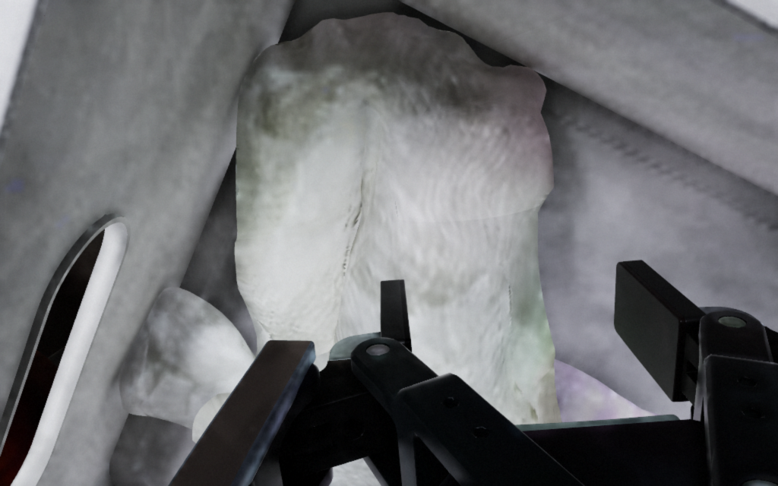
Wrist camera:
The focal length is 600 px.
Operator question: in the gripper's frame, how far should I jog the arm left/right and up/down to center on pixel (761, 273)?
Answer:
right: 12.9 centimetres / down: 2.7 centimetres
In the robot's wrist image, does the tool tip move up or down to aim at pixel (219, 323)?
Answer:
down
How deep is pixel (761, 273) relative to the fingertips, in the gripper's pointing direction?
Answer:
8.1 centimetres
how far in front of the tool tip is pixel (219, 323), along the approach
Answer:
4.6 centimetres
